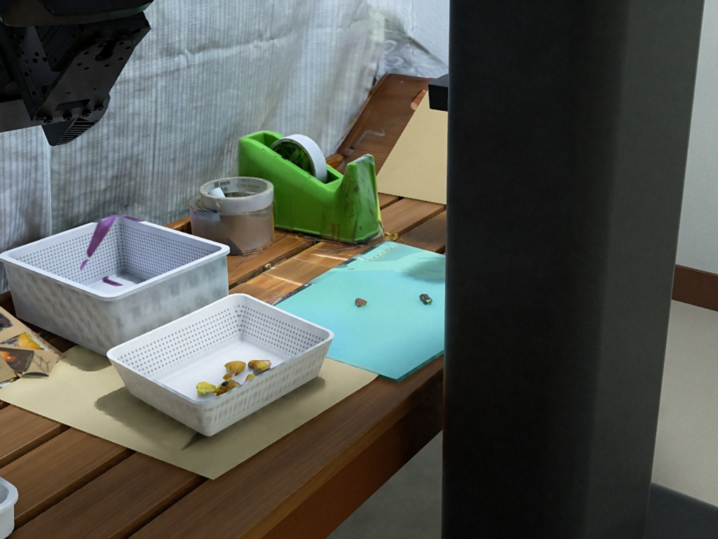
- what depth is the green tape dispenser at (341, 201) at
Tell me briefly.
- I'd say 1.209 m.
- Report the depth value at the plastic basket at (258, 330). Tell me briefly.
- The camera is 0.940 m from the plastic basket at (258, 330).
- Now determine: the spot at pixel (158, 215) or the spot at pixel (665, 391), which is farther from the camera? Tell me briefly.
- The spot at pixel (665, 391) is more distant.
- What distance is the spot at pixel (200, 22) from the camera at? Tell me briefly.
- Maybe 1.177 m.
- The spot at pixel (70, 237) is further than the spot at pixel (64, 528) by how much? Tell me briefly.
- About 0.366 m further away.
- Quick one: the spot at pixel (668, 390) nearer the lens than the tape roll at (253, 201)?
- no
